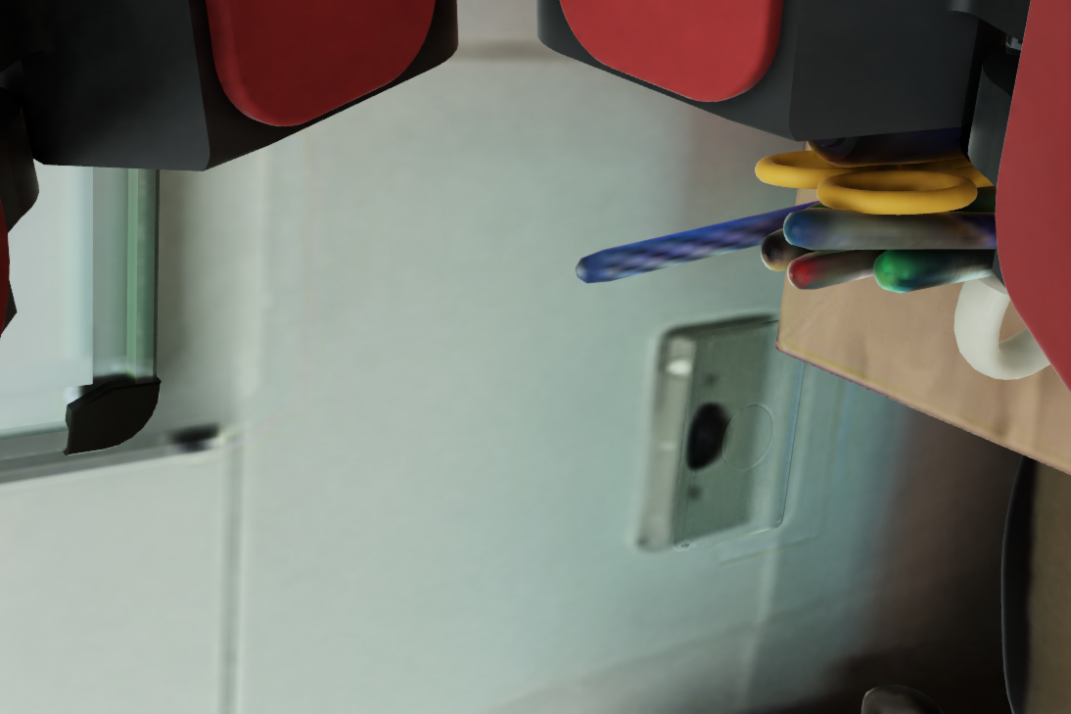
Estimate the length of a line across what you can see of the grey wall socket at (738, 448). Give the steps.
True size ≈ 11.6 cm
Endpoints: (727, 540), (753, 324)
Size in pixels = sqrt((753 - 727)^2 + (540 - 324)^2) = 218 px
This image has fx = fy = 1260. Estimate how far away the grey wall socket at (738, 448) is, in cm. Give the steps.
Depth = focal length * true size / size in pixels = 1260 * 11.6 / 218 = 67.0 cm
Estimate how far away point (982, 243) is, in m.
0.29
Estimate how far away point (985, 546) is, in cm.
78.4
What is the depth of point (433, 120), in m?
0.50
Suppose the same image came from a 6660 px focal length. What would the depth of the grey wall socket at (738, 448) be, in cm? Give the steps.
Depth = focal length * true size / size in pixels = 6660 * 11.6 / 218 = 354.4 cm
